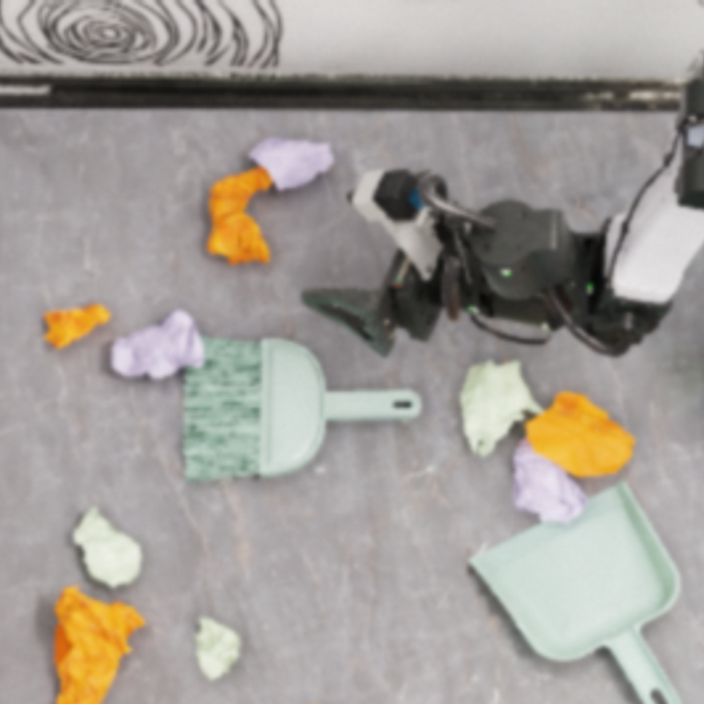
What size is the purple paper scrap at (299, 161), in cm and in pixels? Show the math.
True size ~ 4.8 cm
Opposite edges: (275, 137), (314, 177)
Size in the image = sqrt((314 - 275)**2 + (177 - 137)**2) = 56 px
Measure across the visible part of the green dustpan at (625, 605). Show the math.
True size ~ 13.0 cm
Opposite edges: (543, 656), (679, 574)
Size in the image = sqrt((679 - 543)**2 + (656 - 574)**2) = 159 px
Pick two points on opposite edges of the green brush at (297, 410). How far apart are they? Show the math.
True size ~ 19.4 cm
Opposite edges: (185, 410), (420, 410)
Size in the image = 420 - 185 = 235 px
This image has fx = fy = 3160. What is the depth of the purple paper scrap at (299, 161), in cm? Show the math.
Depth = focal length * true size / size in the image = 3160 * 4.8 / 56 = 270.9 cm
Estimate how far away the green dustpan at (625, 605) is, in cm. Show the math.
Depth = focal length * true size / size in the image = 3160 * 13.0 / 159 = 258.4 cm
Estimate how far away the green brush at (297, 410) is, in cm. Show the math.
Depth = focal length * true size / size in the image = 3160 * 19.4 / 235 = 260.9 cm
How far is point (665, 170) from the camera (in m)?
2.328
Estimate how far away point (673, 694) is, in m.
2.502
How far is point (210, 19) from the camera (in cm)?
271.1
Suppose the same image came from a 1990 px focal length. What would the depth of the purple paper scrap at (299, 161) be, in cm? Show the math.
Depth = focal length * true size / size in the image = 1990 * 4.8 / 56 = 170.6 cm
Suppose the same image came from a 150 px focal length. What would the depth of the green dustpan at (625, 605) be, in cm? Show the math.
Depth = focal length * true size / size in the image = 150 * 13.0 / 159 = 12.3 cm
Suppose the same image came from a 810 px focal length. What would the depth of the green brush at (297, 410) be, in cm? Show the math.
Depth = focal length * true size / size in the image = 810 * 19.4 / 235 = 66.9 cm
